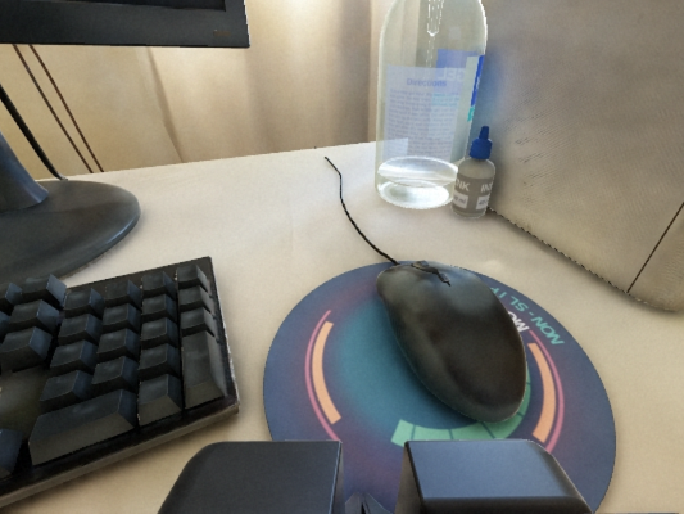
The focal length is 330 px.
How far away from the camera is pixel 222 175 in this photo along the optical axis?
44.5 centimetres

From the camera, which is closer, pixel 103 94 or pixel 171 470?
pixel 171 470

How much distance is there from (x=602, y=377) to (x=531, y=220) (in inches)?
6.28

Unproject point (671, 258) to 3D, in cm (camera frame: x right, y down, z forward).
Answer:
(21.9, 0.1, 20.4)

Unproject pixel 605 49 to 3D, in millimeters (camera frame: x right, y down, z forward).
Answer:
(179, -140, 212)

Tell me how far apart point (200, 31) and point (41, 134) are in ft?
2.747

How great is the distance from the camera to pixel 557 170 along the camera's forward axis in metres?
0.264

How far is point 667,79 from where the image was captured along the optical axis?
0.606 feet

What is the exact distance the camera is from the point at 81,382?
167 millimetres

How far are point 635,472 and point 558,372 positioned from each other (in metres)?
0.053

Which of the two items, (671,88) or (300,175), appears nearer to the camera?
(671,88)

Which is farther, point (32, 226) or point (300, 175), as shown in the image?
point (300, 175)

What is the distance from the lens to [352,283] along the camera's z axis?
0.833 feet

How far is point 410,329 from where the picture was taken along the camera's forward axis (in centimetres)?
17.8

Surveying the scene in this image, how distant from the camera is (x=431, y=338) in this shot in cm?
16.8

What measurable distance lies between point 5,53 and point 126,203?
2.351 feet

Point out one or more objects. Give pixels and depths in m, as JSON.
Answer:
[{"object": "black keyboard", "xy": [26, 370], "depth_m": 0.185}, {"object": "clear plastic bottle", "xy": [451, 55], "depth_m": 0.267}, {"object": "black mouse", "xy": [453, 361], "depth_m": 0.160}, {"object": "small bottle", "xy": [474, 206], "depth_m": 0.327}]

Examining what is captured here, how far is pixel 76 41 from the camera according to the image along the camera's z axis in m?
0.230
